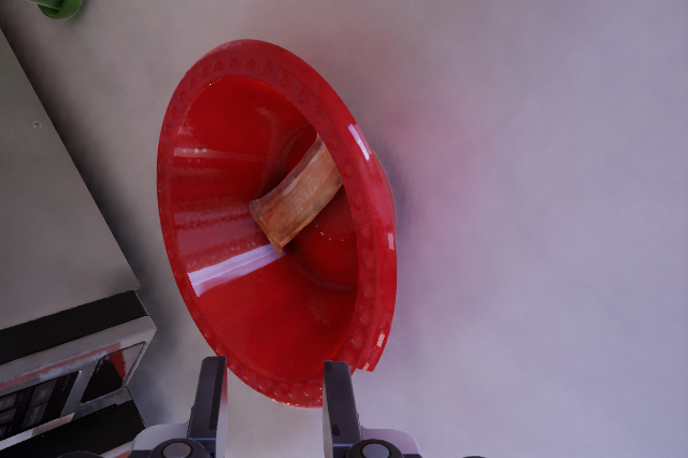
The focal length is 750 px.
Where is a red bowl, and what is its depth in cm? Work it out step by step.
Location: (237, 104)
Endpoints: (186, 73), (364, 370)
Span in the image = sqrt((364 - 186)^2 + (370 - 73)^2) = 346 px
Real span ≈ 14.1 cm
Depth = focal length * real span / span in the image = 750 * 14.1 / 346 = 30.6 cm
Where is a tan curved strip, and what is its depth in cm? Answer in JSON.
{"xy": [320, 172], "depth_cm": 32.0}
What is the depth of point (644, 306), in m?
0.231
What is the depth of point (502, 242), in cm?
26.7
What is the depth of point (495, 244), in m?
0.270
